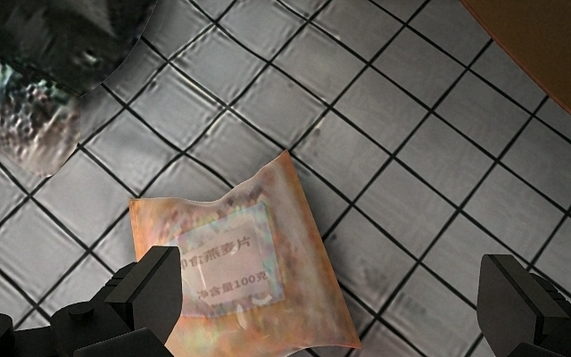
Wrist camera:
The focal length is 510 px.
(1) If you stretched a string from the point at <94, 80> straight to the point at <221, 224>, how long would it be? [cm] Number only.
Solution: 12.7
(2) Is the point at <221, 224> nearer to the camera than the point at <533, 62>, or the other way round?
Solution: point at <533, 62>
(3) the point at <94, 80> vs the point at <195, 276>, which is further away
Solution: point at <94, 80>
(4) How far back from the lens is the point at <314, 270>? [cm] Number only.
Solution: 25.4
